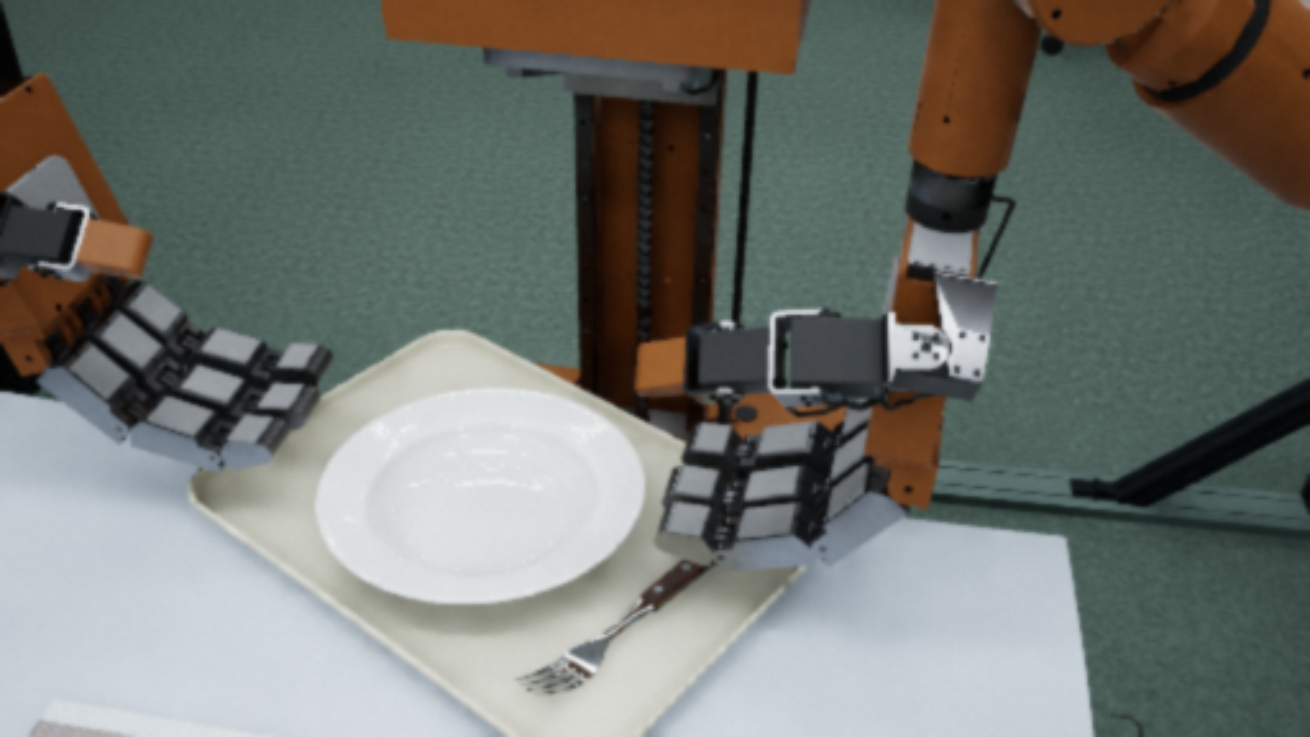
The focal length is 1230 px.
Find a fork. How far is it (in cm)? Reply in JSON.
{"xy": [669, 584], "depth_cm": 77.3}
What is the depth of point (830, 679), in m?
0.735
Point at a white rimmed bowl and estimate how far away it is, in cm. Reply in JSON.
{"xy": [489, 515], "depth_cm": 82.2}
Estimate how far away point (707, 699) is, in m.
0.721
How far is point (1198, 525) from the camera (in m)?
1.794
